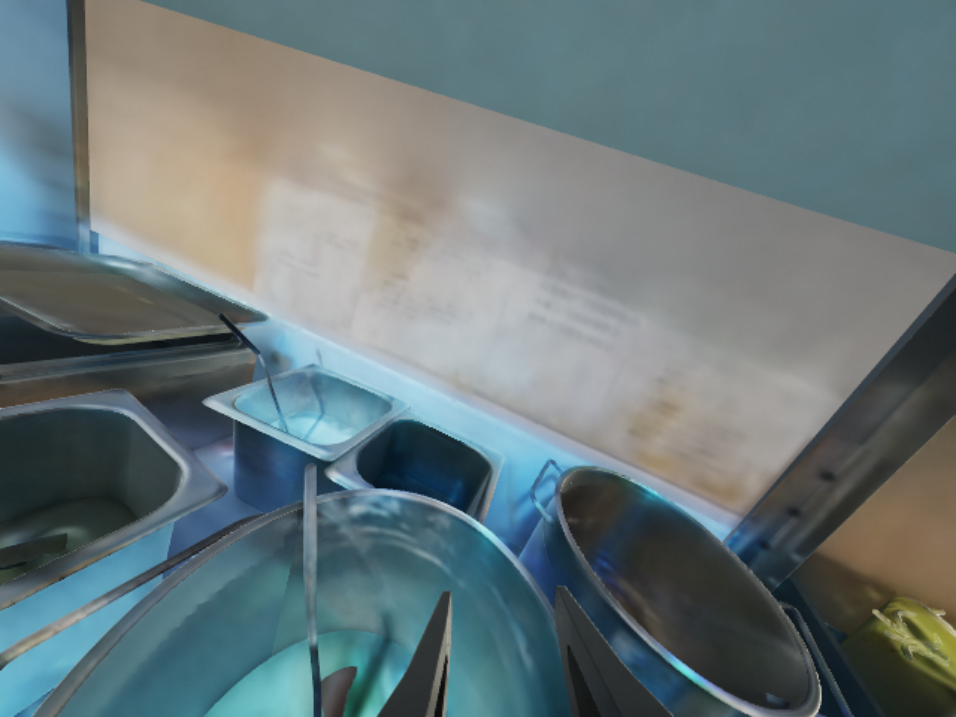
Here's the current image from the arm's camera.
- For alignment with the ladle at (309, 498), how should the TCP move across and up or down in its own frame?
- left 11.7 cm, down 1.7 cm
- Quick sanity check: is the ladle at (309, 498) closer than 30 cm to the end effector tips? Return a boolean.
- true
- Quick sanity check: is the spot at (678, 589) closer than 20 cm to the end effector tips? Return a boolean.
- false
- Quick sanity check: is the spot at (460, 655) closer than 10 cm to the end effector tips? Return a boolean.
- false
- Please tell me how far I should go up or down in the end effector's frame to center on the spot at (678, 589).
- down 22.4 cm
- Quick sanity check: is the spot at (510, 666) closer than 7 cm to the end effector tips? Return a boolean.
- false
